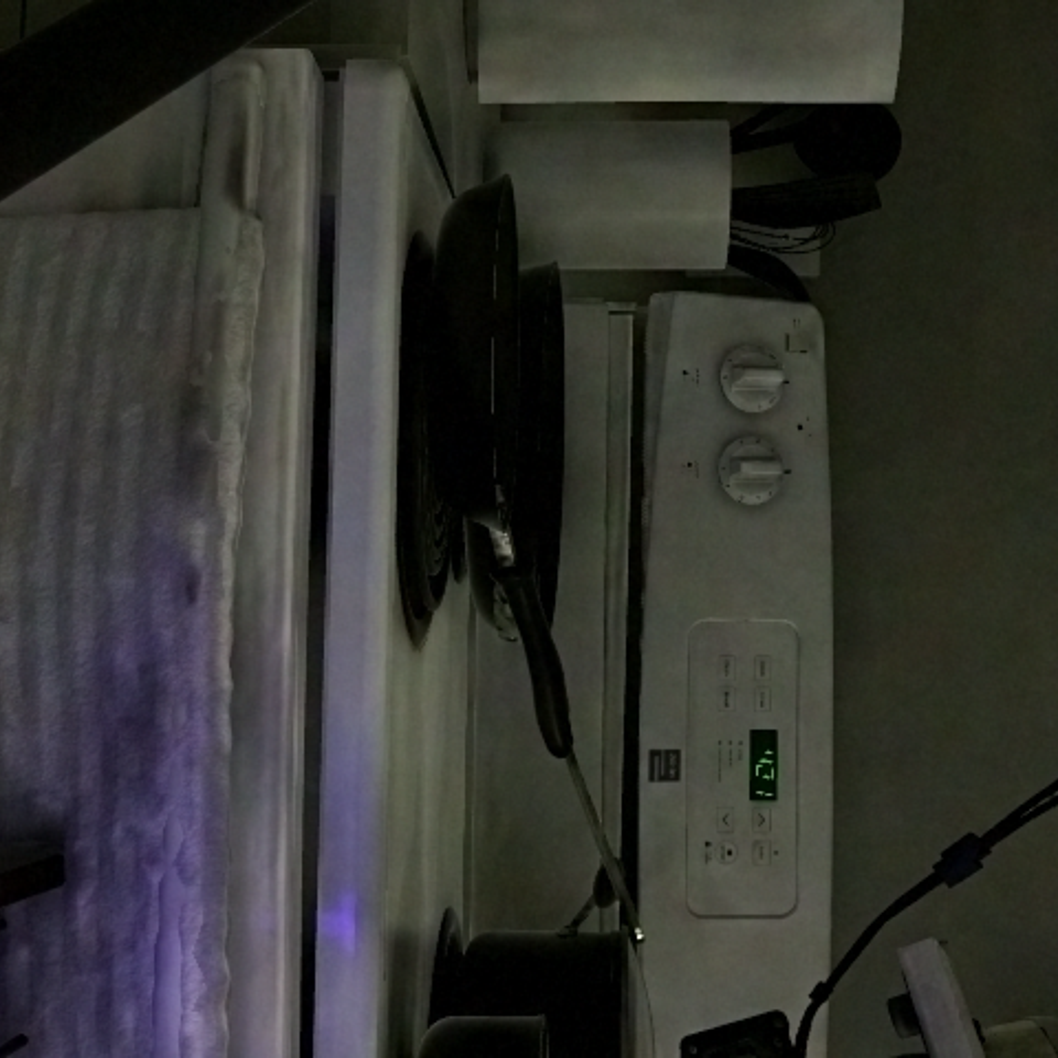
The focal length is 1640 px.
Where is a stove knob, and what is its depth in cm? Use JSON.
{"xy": [763, 386], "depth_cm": 130.2}
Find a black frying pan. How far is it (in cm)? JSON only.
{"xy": [483, 483], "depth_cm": 87.3}
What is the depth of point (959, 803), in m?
1.40
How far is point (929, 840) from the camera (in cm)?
139.6
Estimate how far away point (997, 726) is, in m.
1.40
